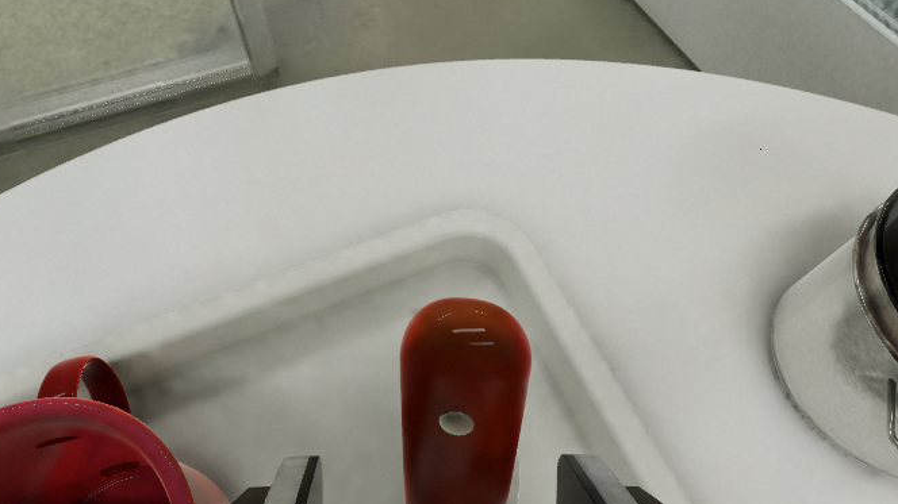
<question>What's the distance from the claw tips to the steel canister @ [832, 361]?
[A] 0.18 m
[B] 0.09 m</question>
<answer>A</answer>
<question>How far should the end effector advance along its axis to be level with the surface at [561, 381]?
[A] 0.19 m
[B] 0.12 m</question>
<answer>B</answer>
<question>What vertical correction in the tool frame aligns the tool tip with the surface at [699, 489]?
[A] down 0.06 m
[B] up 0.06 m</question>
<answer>A</answer>
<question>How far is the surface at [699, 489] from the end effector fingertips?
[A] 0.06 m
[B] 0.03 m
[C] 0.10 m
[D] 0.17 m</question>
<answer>D</answer>
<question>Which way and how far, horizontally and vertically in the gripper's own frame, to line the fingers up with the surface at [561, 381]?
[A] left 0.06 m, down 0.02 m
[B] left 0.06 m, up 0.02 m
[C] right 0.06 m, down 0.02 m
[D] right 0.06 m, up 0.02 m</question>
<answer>C</answer>
